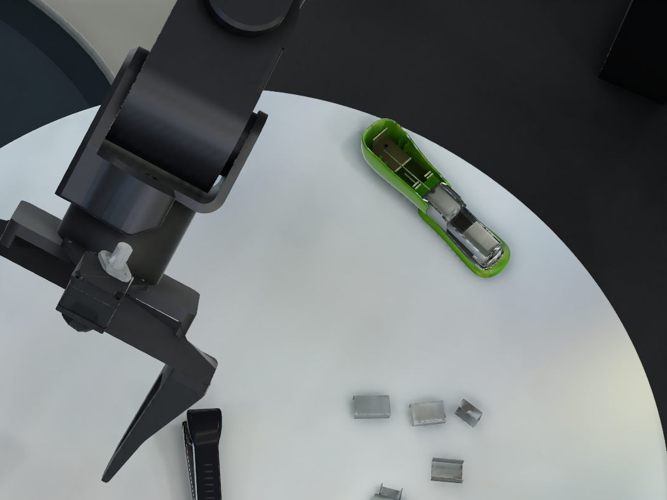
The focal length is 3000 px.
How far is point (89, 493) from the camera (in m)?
1.700
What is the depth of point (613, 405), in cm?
175.5
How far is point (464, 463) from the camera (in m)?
1.732
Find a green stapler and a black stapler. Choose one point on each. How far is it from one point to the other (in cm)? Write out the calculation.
Green stapler: pixel (408, 161), depth ≈ 179.4 cm
Black stapler: pixel (205, 428), depth ≈ 168.0 cm
Gap in the image plane ≈ 19.8 cm
Depth gap = 179.4 - 168.0 = 11.4 cm
Distance = √(gap in the image plane² + depth gap²) = √(19.8² + 11.4²) = 22.8 cm
